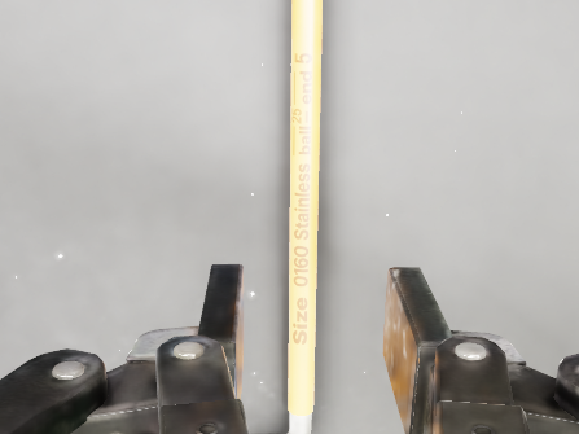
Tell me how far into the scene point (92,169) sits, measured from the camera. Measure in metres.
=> Roughly 0.223 metres from the viewpoint.
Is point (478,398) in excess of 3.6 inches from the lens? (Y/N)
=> Y.
